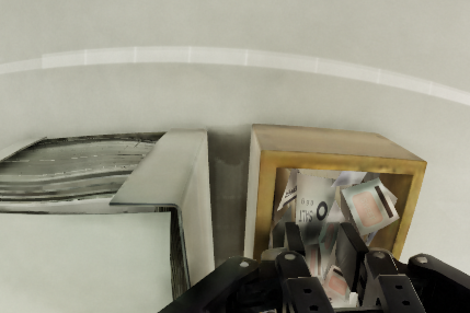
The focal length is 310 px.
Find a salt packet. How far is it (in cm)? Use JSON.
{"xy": [308, 205], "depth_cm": 15.6}
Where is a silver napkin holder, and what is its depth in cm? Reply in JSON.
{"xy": [169, 170], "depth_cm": 11.5}
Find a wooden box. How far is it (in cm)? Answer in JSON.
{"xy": [397, 172], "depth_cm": 14.7}
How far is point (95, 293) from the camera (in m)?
0.111
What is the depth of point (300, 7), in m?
0.163
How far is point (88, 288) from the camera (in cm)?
11.0
